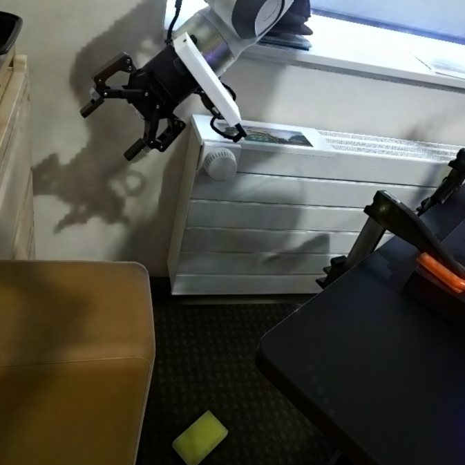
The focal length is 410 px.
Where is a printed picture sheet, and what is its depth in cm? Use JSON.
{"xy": [461, 72], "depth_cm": 106.0}
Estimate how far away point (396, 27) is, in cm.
126.7
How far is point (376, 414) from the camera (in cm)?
24.4
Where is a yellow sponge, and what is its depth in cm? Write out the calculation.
Position in the image: (213, 430)
Edge pixels: (180, 458), (219, 421)
Span in pixels = sqrt((219 - 180)^2 + (458 - 421)^2) = 54 px
True span: about 11.6 cm
Distance from the camera = focal length * true span / span in pixels = 410 * 11.6 / 54 = 88.1 cm
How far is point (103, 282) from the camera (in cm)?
33.5
